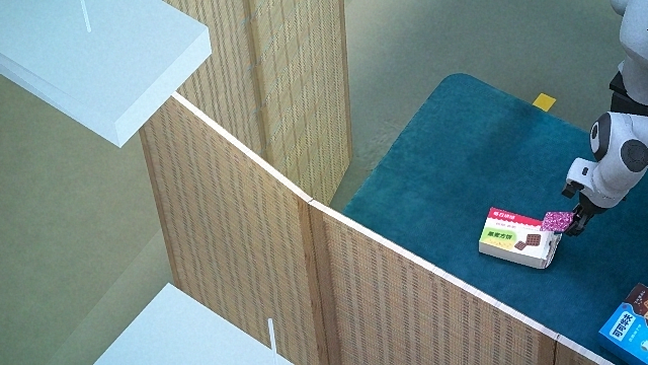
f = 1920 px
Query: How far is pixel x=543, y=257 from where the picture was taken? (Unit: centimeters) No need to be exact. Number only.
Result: 444
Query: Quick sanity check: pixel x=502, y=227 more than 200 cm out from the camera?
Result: Yep
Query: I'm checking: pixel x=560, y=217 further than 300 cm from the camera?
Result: Yep
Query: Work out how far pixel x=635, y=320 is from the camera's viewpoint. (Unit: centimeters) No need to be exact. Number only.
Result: 432
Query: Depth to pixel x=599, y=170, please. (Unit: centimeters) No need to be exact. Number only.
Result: 418
